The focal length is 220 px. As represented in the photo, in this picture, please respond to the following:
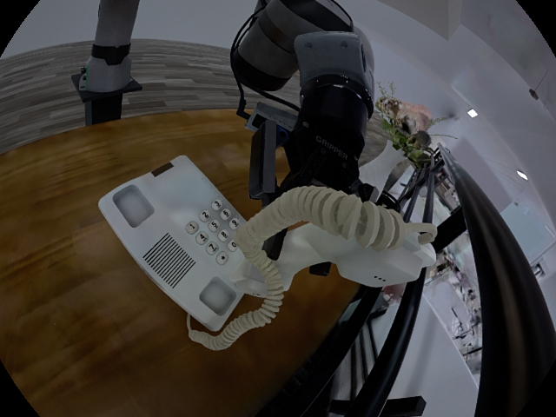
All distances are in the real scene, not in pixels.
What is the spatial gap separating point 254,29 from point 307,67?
0.369 feet

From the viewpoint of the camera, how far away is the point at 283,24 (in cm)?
18.4

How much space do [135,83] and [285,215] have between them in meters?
0.713

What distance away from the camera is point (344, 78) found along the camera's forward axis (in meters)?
0.185

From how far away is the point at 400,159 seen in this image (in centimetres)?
43.8

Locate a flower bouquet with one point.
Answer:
(410, 122)

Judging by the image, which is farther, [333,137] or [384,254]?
[333,137]

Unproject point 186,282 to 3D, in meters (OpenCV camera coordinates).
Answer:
(-0.107, 0.086, 0.228)

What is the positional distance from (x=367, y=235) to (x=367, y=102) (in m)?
0.206

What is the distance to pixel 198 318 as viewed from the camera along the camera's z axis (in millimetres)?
218

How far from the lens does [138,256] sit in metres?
0.205

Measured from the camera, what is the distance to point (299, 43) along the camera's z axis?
162mm

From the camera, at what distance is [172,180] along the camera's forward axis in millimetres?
278

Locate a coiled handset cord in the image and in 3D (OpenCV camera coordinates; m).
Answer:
[319,212], at (0.012, 0.001, 0.065)

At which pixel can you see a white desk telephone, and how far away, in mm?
[162, 235], 235 mm

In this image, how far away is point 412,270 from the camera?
8.7 centimetres

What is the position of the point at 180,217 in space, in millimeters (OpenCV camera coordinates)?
(-126, 12, 262)

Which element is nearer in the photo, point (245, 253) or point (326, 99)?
point (245, 253)

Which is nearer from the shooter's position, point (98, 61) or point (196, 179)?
point (196, 179)

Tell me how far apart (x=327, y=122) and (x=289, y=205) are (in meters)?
0.130
